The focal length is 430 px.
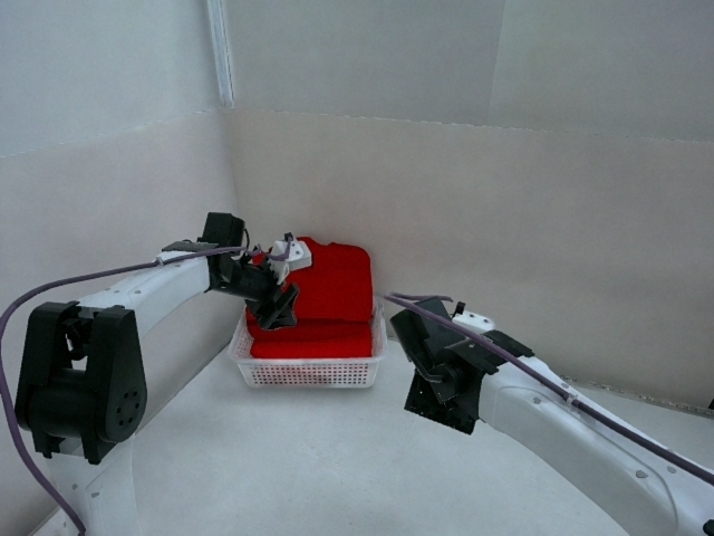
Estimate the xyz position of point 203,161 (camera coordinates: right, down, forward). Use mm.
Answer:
(-345, -240, 957)

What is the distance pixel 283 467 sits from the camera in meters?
0.78

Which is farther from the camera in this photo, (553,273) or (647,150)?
(553,273)

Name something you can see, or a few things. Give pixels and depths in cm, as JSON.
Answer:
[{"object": "white plastic basket", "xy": [380, 334], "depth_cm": 95.3}]

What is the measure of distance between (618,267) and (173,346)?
97.6 cm

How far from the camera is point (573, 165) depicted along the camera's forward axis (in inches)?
31.72

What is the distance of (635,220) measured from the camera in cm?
81.5

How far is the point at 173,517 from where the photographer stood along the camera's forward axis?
0.70 metres

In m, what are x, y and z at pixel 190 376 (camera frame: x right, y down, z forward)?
(-0.409, 0.267, 1.043)

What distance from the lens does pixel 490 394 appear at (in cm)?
37.2

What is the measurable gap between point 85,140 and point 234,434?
594 millimetres

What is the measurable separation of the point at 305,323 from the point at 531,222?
54.8 centimetres

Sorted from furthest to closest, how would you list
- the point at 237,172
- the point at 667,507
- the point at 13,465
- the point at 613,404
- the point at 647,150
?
the point at 237,172
the point at 613,404
the point at 647,150
the point at 13,465
the point at 667,507

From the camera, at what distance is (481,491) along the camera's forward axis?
0.75 m

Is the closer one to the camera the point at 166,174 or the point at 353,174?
the point at 166,174

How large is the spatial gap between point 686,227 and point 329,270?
71.9 cm

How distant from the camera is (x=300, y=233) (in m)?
1.08

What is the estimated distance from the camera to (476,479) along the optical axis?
0.77 metres
